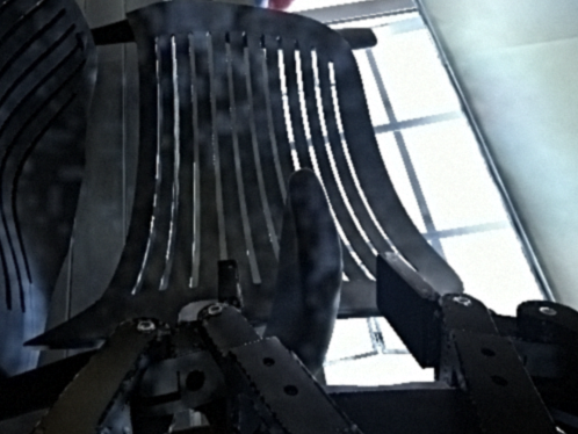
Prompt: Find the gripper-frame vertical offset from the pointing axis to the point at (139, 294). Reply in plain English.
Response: Jog 8.7 cm down.

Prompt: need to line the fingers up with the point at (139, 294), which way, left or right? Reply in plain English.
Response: I'm going with left.

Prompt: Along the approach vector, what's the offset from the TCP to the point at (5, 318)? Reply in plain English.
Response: That'd be 15.9 cm.

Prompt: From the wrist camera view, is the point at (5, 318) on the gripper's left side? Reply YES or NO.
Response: YES.

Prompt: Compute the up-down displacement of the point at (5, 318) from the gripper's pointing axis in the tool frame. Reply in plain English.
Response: 10.1 cm down in the tool frame.

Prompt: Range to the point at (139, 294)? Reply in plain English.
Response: The camera is 34.2 cm from the point at (139, 294).

